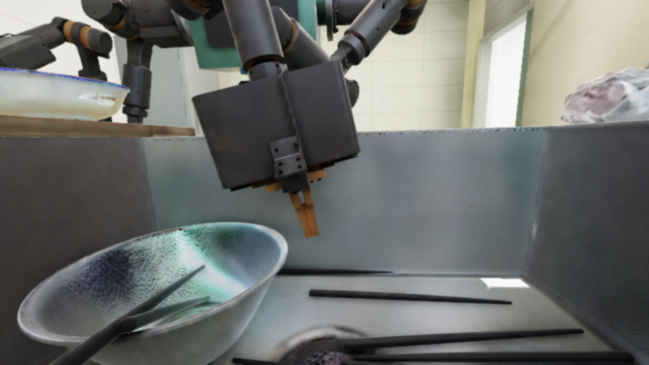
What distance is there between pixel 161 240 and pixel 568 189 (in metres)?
0.495

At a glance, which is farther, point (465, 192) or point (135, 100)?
point (135, 100)

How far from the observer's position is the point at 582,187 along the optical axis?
26.8 centimetres

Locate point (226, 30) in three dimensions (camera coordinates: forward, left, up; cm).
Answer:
(61.2, 24.6, 37.9)

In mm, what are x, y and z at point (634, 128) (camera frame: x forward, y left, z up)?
(223, -282, 50)

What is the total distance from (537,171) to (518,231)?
0.279 feet

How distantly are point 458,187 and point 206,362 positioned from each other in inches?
13.62

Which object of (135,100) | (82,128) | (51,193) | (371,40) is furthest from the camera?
(135,100)

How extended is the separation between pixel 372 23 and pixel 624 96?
415 millimetres

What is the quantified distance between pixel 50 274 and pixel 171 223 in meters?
0.142

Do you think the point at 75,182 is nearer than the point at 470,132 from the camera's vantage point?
Yes

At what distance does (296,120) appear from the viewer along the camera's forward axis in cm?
22.7

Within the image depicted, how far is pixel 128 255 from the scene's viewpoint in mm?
281

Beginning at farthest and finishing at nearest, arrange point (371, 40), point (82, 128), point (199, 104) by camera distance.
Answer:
point (371, 40)
point (82, 128)
point (199, 104)

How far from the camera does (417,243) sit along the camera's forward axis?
1.157 feet

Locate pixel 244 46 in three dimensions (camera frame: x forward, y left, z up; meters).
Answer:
(0.222, 0.072, 0.123)

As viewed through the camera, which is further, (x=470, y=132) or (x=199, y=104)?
(x=470, y=132)

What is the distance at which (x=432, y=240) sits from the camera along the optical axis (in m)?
0.350

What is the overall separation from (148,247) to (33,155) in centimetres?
13.9

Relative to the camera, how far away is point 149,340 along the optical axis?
156 mm

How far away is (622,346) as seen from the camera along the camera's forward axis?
0.737 feet

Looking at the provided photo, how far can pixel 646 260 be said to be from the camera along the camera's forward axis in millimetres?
211

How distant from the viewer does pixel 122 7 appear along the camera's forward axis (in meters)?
0.636
